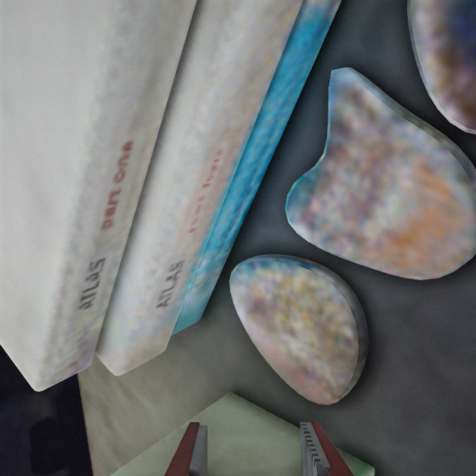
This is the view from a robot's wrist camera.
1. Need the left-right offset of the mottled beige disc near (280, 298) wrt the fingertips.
11 mm to the right
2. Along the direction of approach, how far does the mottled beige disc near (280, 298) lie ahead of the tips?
about 11 mm
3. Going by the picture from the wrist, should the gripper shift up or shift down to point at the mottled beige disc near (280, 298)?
up
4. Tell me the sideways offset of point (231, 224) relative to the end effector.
9 mm to the left
